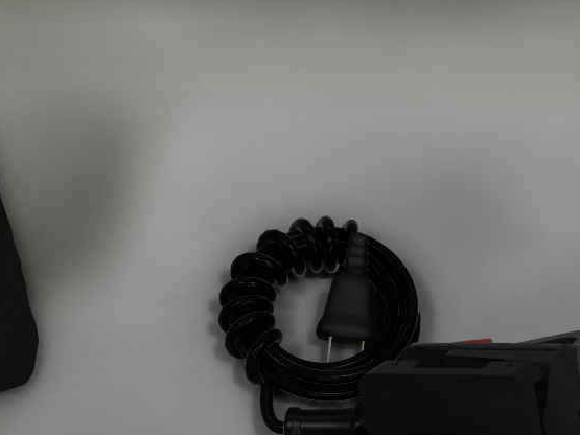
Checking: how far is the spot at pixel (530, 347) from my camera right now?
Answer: Approx. 102.0 centimeters.
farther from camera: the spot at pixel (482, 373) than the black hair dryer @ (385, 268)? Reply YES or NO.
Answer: NO.
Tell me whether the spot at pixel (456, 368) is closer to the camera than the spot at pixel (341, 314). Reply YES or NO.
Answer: YES.
